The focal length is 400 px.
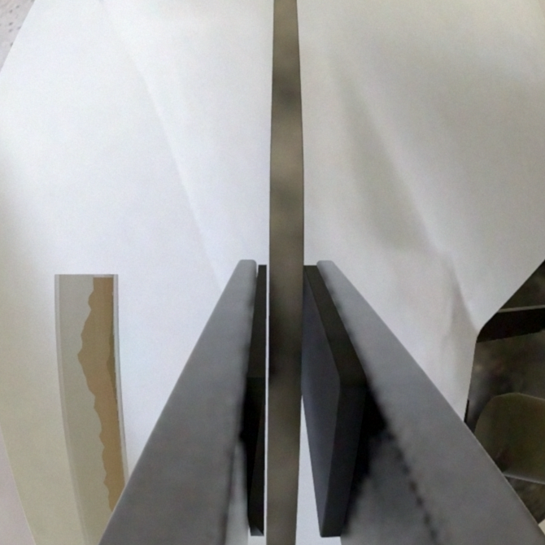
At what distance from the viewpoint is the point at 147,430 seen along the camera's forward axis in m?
0.118

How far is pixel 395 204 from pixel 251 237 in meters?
0.045

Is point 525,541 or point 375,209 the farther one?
point 375,209

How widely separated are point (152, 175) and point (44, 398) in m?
0.083

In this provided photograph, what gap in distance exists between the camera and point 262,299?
0.068 meters

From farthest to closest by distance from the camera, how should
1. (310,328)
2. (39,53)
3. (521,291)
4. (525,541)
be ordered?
(521,291) > (39,53) > (310,328) > (525,541)

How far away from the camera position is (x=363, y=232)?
119 mm

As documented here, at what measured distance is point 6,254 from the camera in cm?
11.7

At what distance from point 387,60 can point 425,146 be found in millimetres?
32

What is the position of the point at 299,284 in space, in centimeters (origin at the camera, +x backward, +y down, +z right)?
(-9.1, 0.3, 0.6)

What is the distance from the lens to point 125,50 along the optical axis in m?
0.118

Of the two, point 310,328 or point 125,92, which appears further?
point 125,92

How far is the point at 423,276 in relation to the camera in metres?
0.119

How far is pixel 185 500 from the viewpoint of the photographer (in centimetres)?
2.4

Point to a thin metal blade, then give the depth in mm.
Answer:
(286, 114), 92 mm

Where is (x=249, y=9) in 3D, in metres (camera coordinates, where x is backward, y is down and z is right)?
(-0.119, -0.091, -0.007)

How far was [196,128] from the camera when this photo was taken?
0.388ft

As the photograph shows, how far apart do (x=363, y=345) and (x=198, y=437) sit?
0.025 metres
